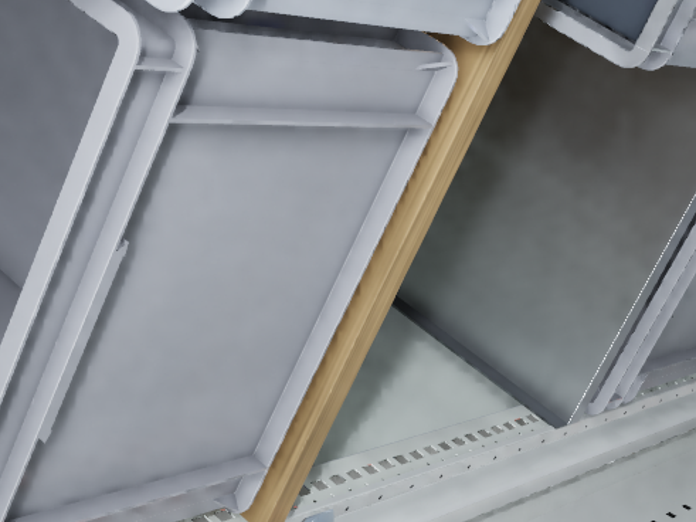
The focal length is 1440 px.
Would the spot at pixel (353, 321) be more than 50 centimeters from the camera in this shot? Yes.
Depth comparison between the spot at pixel (343, 349) and the spot at pixel (223, 92): which is farther? The spot at pixel (343, 349).
The spot at pixel (379, 23) nearer to the lens than the spot at pixel (455, 343)? Yes.
How far does the camera sit from the spot at pixel (584, 305), in cm? 152.0 centimeters.
Find the distance between the spot at pixel (228, 50) and the camera. Answer in cm. 79.4 centimeters.
how far apart the spot at pixel (584, 305) and the spot at pixel (343, 349)
Answer in cm. 52.9 centimeters.
I want to know how far the spot at pixel (228, 50) is from the spot at pixel (455, 343). Answer in cm. 85.7 centimeters.
